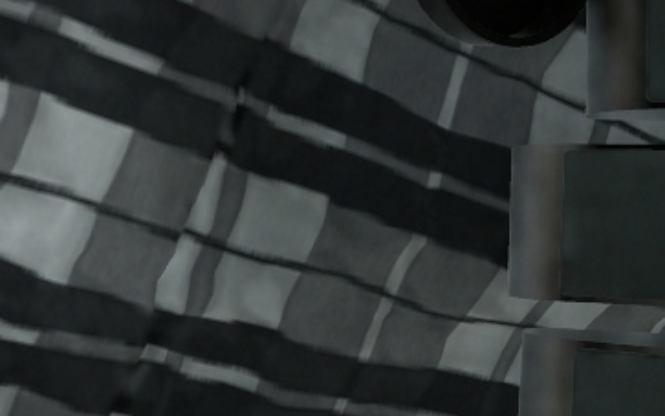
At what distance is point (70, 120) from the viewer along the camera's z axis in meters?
0.15

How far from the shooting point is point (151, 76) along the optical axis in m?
0.14

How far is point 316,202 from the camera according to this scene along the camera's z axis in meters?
0.16

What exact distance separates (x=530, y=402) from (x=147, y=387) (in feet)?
0.28

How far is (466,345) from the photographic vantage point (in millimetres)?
189

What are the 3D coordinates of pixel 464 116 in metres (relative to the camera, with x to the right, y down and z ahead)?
(0.030, -0.021, 0.173)

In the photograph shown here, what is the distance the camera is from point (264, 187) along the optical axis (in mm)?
157

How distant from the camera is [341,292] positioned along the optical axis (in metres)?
0.17

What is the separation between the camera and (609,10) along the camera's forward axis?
4.79 inches

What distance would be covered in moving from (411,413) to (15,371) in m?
0.09

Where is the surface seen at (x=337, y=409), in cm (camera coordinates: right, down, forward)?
(0.1, 4.8, 18.0)

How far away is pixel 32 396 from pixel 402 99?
0.10 metres

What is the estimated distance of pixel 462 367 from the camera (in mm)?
192

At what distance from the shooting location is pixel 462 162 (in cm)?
17.3

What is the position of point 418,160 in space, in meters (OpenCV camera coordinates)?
(0.019, -0.010, 0.169)

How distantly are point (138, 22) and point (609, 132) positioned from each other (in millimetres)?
115
